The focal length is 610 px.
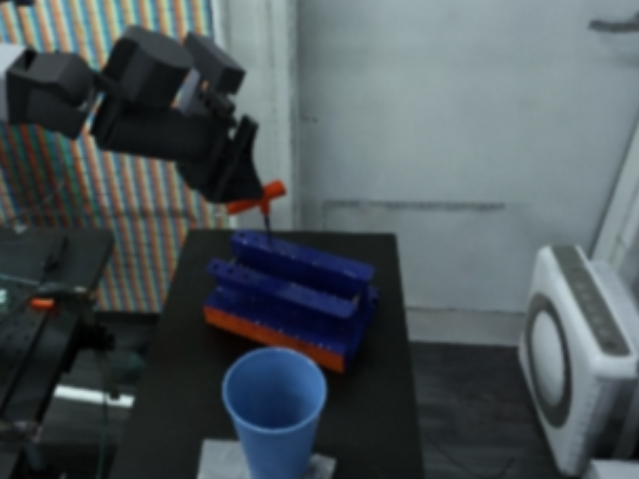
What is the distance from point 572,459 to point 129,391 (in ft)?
4.013

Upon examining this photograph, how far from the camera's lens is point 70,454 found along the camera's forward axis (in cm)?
170.4

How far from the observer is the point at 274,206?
68.43 inches

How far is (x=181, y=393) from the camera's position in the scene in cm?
70.9

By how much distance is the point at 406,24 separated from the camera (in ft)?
5.049

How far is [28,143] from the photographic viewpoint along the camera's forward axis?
158.2 cm

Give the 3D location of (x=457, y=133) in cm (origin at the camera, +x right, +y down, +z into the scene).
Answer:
(36.7, -29.4, 173.3)

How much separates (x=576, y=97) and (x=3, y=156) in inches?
60.85

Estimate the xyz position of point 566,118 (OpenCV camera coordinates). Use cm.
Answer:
(63.7, -32.2, 170.0)

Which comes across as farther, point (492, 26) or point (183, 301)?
point (492, 26)

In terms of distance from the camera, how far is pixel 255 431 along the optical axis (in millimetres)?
529

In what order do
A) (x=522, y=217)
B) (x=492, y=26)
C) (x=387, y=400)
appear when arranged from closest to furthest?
(x=387, y=400) → (x=492, y=26) → (x=522, y=217)

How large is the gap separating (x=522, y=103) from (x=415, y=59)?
1.018 feet

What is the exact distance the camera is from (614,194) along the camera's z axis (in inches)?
72.23

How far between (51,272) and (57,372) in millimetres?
207

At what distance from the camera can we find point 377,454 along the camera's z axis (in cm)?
66.1

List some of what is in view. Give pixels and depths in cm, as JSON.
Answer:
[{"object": "air purifier", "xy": [572, 307], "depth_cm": 156.7}, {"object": "blue cup", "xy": [272, 402], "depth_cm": 62.5}, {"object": "blue rack", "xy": [286, 288], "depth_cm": 72.8}]
